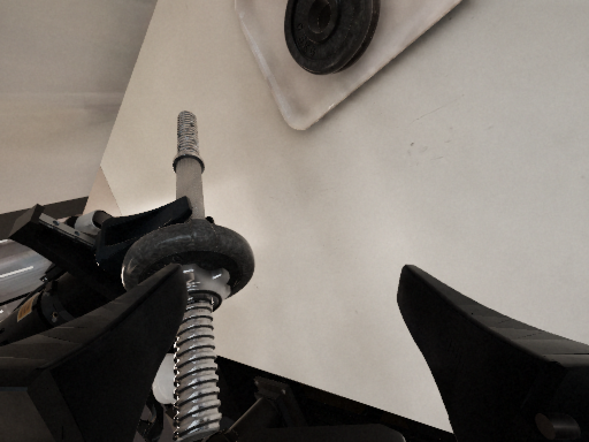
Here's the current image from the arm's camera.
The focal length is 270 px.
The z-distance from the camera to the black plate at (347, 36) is 234 mm.
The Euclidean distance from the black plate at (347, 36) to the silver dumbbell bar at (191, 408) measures 292 mm.
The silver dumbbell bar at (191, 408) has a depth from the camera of 137 mm.
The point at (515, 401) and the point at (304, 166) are 317 mm apart.
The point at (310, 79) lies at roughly 306 mm from the camera.
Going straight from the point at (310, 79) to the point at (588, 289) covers 315 mm.
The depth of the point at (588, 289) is 207 mm.
